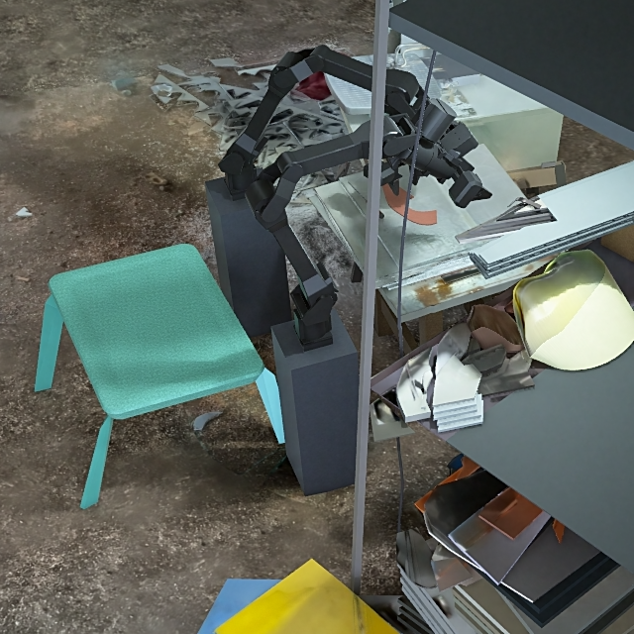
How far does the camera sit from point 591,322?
260.6 cm

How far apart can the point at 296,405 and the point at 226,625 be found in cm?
46.6

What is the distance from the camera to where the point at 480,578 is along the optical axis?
104.11 inches

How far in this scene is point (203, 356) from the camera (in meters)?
3.002

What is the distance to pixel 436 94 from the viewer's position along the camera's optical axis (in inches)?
132.77

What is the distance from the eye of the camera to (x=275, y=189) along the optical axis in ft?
8.487

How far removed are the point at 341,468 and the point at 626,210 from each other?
847mm

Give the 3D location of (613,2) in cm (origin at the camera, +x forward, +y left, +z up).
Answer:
(208.5, -43.3, 45.9)

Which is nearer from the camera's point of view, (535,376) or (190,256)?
(535,376)

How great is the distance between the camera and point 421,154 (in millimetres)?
2648

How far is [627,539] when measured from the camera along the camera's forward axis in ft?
7.436

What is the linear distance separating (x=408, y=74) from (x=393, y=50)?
147.0 centimetres

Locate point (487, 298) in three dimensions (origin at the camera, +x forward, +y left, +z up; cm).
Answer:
(340.4, -40.7, 4.4)

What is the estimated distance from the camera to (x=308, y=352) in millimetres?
2868

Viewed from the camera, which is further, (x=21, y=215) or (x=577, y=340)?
(x=21, y=215)

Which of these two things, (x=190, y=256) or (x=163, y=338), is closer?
(x=163, y=338)

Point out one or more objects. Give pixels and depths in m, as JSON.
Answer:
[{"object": "curved yellow-green sheet", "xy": [570, 313], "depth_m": 2.596}, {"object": "dark plate", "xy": [470, 497], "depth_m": 2.619}, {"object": "teal stool", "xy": [142, 339], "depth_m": 3.041}]

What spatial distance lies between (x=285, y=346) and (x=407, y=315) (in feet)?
0.857
